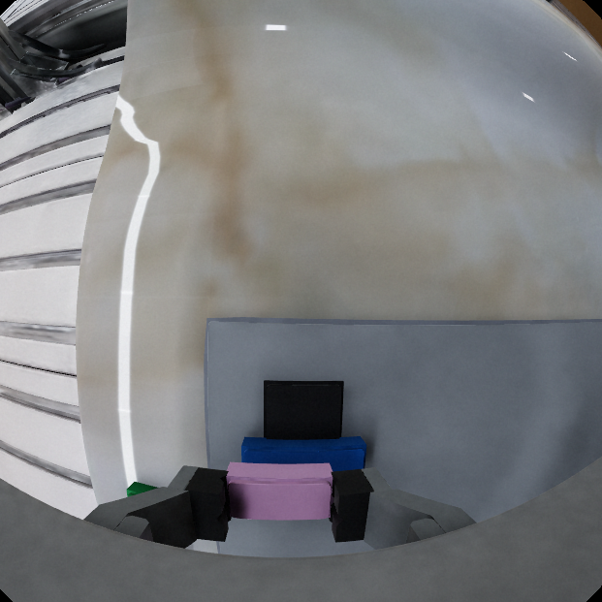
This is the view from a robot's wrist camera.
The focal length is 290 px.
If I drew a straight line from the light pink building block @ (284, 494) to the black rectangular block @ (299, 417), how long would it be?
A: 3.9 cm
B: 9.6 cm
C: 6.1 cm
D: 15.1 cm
A
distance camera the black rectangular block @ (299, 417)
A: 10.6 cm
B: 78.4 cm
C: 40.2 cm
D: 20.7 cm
A
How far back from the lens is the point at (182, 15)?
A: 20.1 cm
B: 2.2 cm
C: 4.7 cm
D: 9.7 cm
D
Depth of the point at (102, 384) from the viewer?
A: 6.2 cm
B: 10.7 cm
B
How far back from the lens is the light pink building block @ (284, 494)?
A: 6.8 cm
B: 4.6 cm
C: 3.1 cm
A
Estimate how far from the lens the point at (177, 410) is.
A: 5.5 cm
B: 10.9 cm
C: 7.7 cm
B
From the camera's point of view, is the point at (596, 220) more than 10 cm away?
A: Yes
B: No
A
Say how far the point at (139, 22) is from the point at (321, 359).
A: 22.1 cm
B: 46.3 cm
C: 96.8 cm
A
